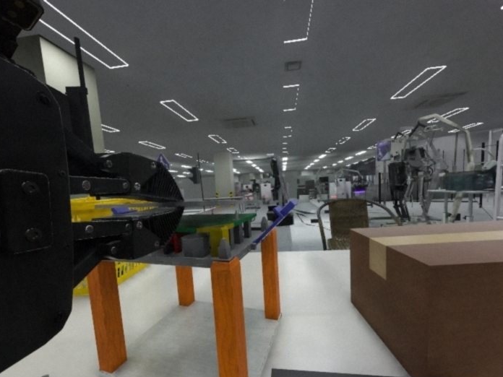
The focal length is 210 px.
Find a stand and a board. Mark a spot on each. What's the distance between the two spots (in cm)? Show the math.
Stand: pixel (197, 375), depth ≈ 21.5 cm
Board: pixel (222, 221), depth ≈ 22.9 cm
Offset across the image ≈ 15.7 cm
Depth offset = 22.9 − 21.5 = 1.4 cm
Distance = √(offset across the image² + depth offset²) = √(15.7² + 1.4²) = 15.8 cm
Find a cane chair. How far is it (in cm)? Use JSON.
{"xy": [341, 212], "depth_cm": 182.9}
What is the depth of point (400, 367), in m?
0.219
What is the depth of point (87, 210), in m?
0.375
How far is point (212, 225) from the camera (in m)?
0.205
